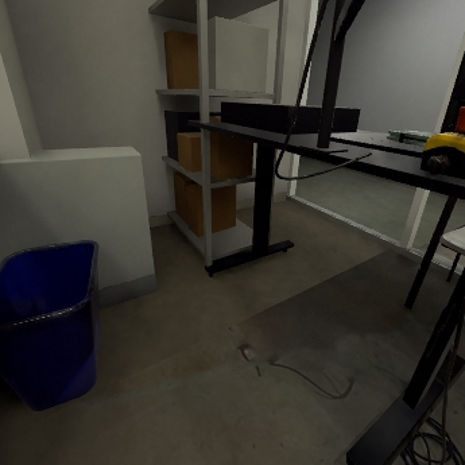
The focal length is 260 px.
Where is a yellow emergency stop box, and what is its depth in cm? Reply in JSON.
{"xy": [442, 154], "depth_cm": 40.4}
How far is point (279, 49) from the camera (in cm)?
121.6
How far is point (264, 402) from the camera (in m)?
0.842
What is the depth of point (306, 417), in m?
0.809
